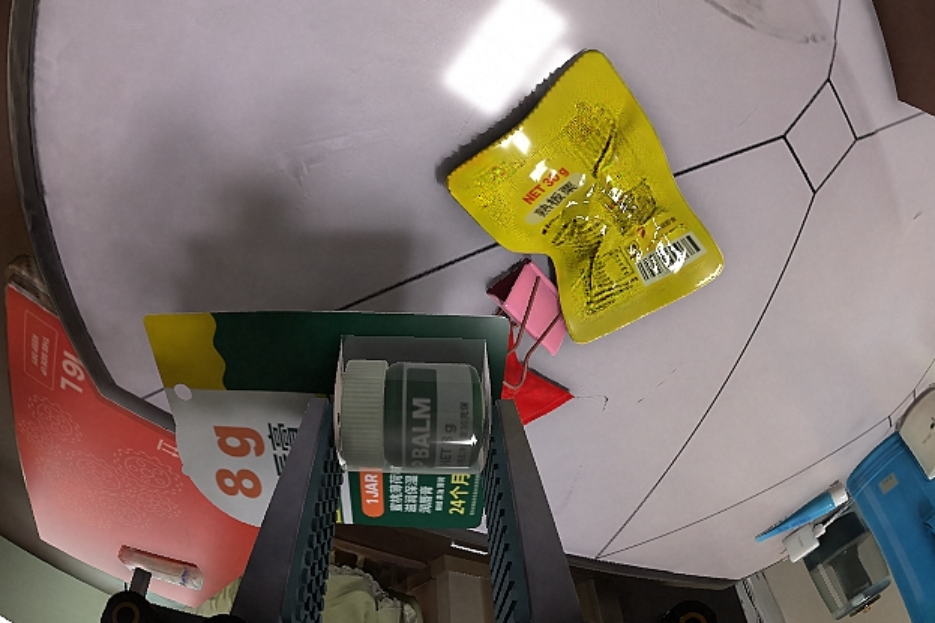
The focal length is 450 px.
the yellow snack packet lateral position vs fingertips: right: 6 cm
fingertip advance needed to reach the pink binder clip at [538, 300]: 8 cm
the yellow snack packet forward distance from tips along the tool axis: 8 cm
left/right shift for the pink binder clip at [538, 300]: right: 5 cm
